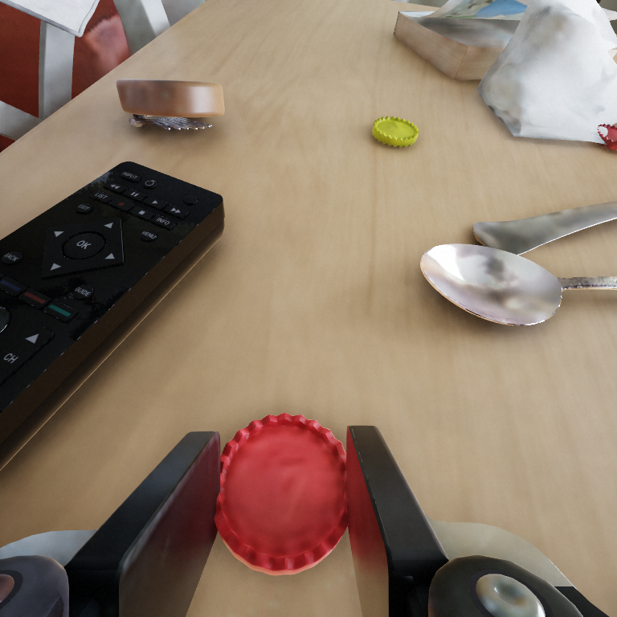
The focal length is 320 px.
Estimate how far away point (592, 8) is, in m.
0.293
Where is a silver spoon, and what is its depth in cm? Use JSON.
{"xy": [468, 269], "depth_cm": 15.4}
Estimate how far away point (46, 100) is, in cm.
29.0
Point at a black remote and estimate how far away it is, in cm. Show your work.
Pixel: (125, 237)
Edges: (7, 235), (121, 343)
Span in pixels = sqrt((121 - 7)^2 + (343 - 235)^2) = 157 px
Physical span ≈ 5.7 cm
Distance = focal length * physical span / span in pixels = 320 * 5.7 / 157 = 11.6 cm
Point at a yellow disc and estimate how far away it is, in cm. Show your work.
Pixel: (386, 129)
Edges: (373, 126), (416, 136)
Span in pixels = sqrt((416 - 373)^2 + (136 - 126)^2) = 44 px
Physical span ≈ 3.1 cm
Distance = focal length * physical span / span in pixels = 320 * 3.1 / 44 = 22.5 cm
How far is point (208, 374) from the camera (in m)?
0.119
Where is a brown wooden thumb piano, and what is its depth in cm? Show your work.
Pixel: (142, 99)
Edges: (120, 103), (224, 106)
Span in pixels = sqrt((224 - 120)^2 + (106 - 103)^2) = 104 px
Physical span ≈ 6.2 cm
Distance = focal length * physical span / span in pixels = 320 * 6.2 / 104 = 19.1 cm
